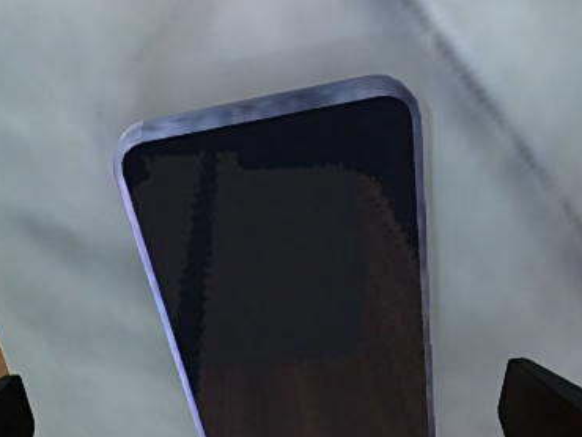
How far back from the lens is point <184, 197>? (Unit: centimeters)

14.7 cm

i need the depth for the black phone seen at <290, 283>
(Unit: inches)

6.4 in

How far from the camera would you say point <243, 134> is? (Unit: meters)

0.140 m

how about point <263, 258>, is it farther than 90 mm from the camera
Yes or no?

yes

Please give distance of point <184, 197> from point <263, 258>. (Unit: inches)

1.1 in

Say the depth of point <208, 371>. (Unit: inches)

6.9 in

